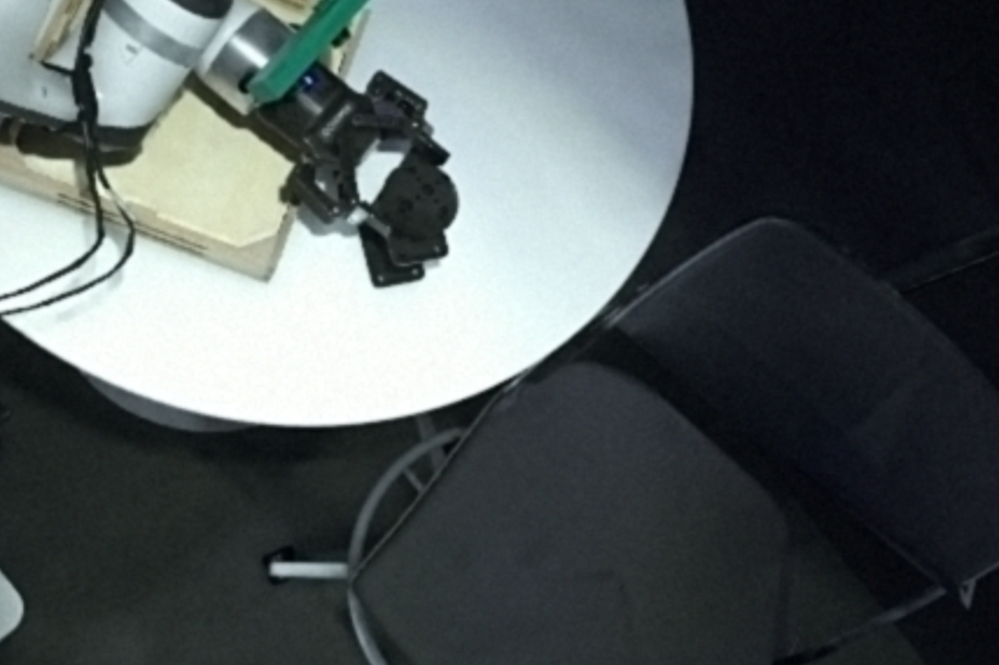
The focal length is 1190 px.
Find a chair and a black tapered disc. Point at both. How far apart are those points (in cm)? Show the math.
Chair: at (671, 568), depth: about 151.3 cm
Black tapered disc: at (404, 192), depth: about 108.0 cm
Difference in the image plane: about 55.8 cm
Depth difference = 151.3 - 108.0 = 43.3 cm
Distance = sqrt(difference in the image plane^2 + depth difference^2) = sqrt(55.8^2 + 43.3^2) = 70.6 cm
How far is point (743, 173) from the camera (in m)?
2.059
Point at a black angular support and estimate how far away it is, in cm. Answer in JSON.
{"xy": [383, 264], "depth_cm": 120.9}
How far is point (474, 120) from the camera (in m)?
1.296
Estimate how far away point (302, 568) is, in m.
2.029
